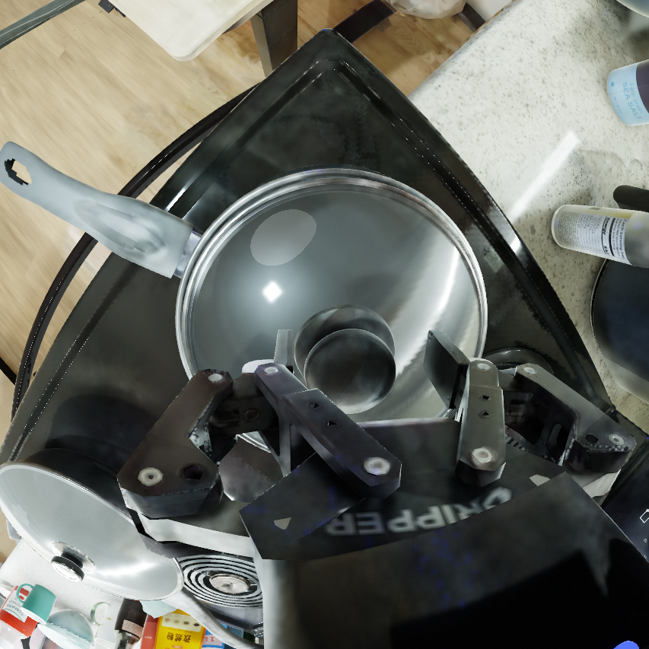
1. You're trying to reach the cooking pot at x=106, y=217. Move left or right?
Left
2. Looking at the image, is point x=464, y=92 situated on the gripper's left or right?
Right
3. Does the ray from the fingers go within 1 inch of point x=478, y=297? Write 1 for yes and 0 for no.
0
4. What left-right and up-down translation of the end effector aligns it with point x=141, y=221, leaving depth alone? No need to be exact.
5 inches to the left; 2 inches up
5. what's the forward distance to point x=464, y=92 from the fingertips along the gripper's pointing direction
No need to be exact.
8 inches
6. Using the camera on my hand, how far up or down is point x=464, y=92 from where I point? No need to be exact.
7 inches up
